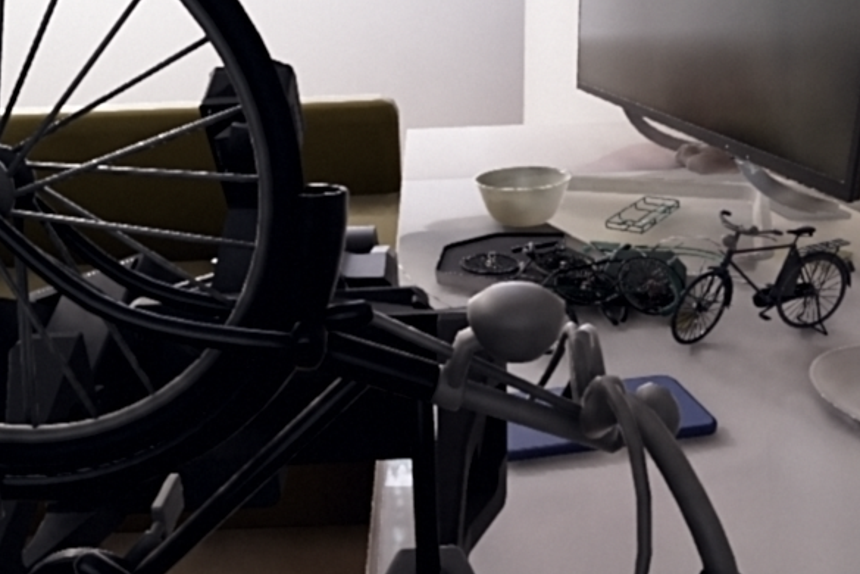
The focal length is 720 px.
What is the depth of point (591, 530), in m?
0.398
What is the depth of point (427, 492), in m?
0.089
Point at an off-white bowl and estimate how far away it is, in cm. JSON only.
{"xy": [531, 184], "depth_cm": 99.6}
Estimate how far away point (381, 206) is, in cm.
171.1
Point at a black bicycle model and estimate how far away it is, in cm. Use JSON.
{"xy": [794, 292], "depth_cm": 61.4}
